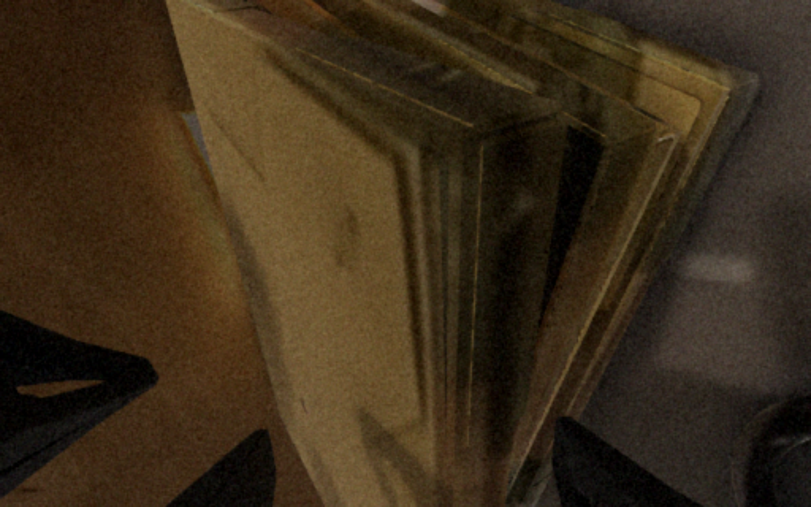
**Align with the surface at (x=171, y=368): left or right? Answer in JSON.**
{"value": "left"}

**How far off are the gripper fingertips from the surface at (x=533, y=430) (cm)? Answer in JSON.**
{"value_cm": 10.3}

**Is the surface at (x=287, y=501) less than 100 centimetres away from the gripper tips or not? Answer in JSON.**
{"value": true}

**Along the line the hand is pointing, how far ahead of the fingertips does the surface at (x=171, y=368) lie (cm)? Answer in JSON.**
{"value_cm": 22.6}

